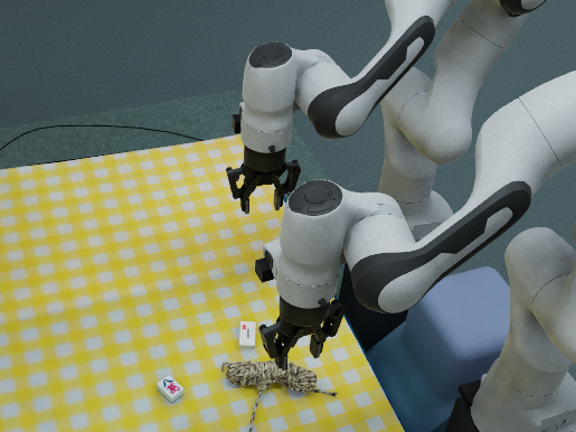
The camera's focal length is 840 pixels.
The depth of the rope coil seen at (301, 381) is 5 ft.
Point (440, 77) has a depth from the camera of 5 ft.
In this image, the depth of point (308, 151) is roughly 11 ft.
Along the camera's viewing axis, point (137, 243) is 6 ft out.
